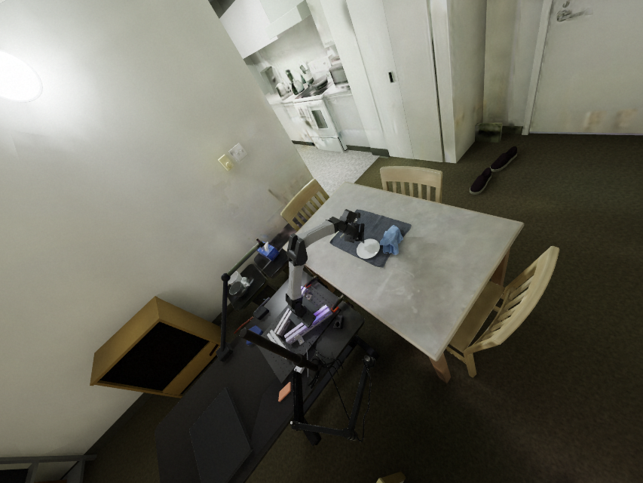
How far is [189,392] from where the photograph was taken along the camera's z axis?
133.6cm

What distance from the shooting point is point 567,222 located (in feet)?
5.381

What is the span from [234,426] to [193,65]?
90.48 inches

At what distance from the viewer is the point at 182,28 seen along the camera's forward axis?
1593mm

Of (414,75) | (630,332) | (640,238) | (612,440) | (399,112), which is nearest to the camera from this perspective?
(612,440)

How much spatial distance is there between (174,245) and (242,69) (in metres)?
1.586

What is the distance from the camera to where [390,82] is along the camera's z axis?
229.6 cm

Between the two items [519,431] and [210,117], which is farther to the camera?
[210,117]

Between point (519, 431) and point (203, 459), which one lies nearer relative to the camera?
point (203, 459)

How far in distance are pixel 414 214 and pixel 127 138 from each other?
79.06 inches

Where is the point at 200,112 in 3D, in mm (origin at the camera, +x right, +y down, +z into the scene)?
(-951, -1005, 1818)

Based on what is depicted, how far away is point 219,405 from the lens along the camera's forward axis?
117.3 cm

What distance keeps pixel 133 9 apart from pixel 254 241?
1838mm

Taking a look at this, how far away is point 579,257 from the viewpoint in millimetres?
1483

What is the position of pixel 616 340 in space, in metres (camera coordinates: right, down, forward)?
(1.566, 0.528, 1.194)

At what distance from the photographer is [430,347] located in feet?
2.988

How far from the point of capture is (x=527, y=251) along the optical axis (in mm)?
1645

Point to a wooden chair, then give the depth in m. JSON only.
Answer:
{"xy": [465, 330], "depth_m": 1.147}

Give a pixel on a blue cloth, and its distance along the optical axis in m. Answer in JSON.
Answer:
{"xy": [390, 244], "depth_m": 1.232}
